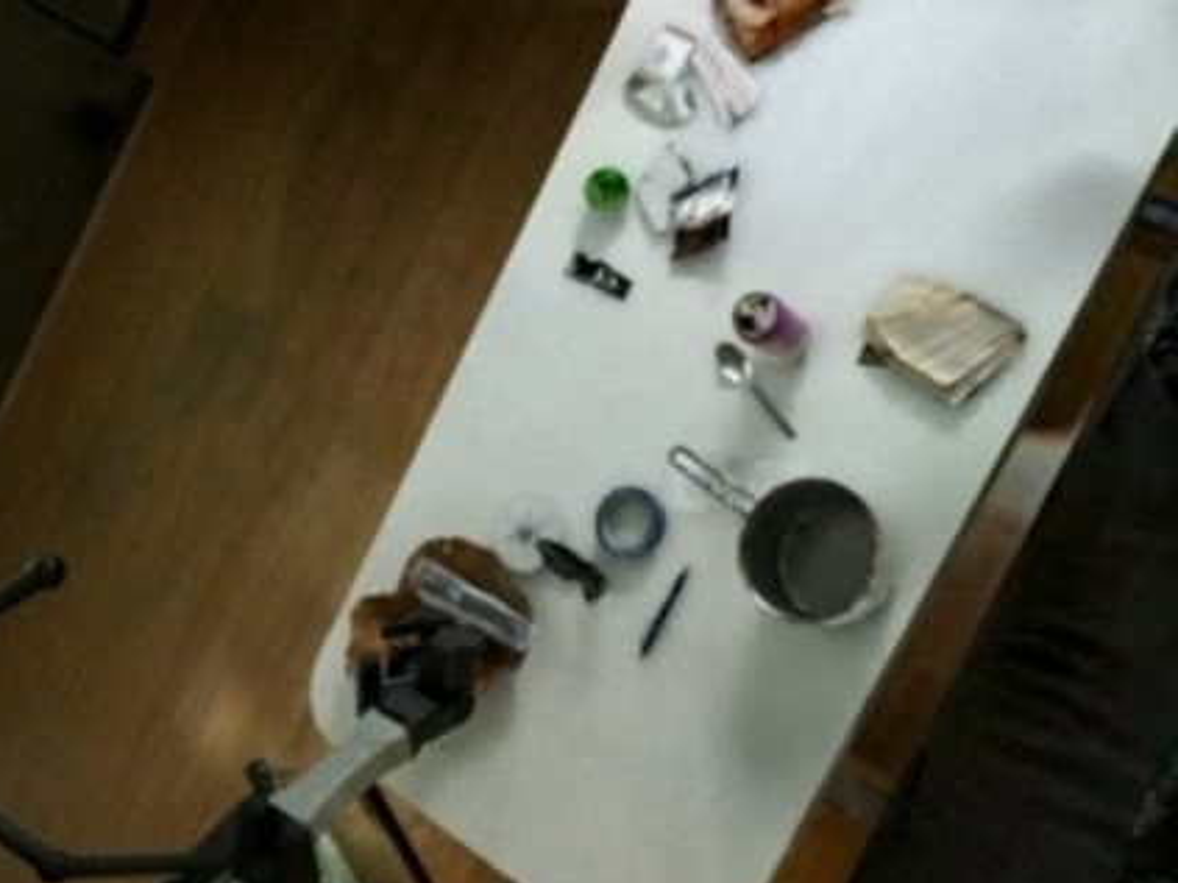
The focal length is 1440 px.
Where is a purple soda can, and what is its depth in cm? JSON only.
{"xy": [775, 318], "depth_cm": 173.3}
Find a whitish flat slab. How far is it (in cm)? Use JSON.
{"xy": [714, 68], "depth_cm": 195.3}
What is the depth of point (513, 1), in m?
3.075
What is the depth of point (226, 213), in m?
3.435
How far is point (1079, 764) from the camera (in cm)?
178.6
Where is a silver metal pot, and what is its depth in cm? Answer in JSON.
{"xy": [814, 558], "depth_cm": 178.1}
